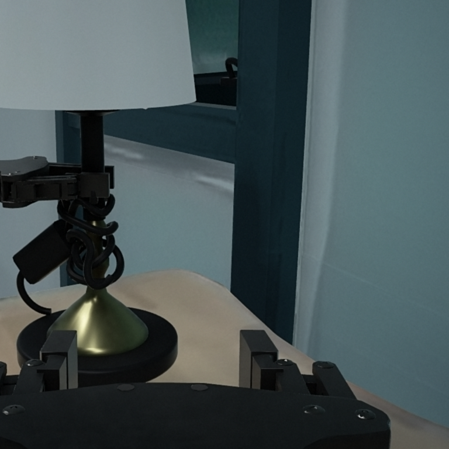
Euclidean distance, fingertips → the spot at (89,210)? Use mm. Just the number. Answer: 327
Euclidean distance, fingertips → the spot at (23,336)? Use mm. Just the number. Answer: 378
